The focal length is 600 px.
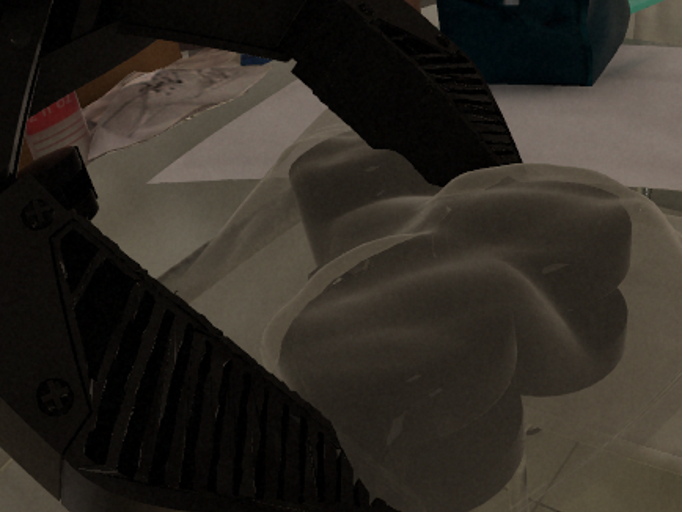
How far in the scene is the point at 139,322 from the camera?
0.081 metres

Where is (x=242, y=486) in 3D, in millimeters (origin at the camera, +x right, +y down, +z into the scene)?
(-13, 28, 71)

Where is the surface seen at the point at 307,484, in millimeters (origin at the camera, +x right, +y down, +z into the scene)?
(-6, 30, 76)

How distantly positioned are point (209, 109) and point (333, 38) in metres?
0.269

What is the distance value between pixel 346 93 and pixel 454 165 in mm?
34

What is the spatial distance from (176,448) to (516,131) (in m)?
0.207

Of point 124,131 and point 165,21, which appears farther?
point 124,131

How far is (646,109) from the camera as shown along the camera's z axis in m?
0.236

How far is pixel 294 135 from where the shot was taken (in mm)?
296

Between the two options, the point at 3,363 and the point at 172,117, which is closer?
the point at 3,363

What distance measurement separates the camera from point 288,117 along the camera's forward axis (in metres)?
0.328

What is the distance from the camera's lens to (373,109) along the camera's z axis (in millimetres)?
151

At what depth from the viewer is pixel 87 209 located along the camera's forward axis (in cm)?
27.3

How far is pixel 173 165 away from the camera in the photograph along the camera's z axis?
309 millimetres

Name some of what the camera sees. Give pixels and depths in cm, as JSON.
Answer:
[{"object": "crumpled white papers", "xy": [113, 124], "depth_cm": 37.0}]

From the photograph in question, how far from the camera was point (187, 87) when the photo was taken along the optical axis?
0.385 metres

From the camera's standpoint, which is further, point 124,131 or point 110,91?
point 110,91

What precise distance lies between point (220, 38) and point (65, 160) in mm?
149
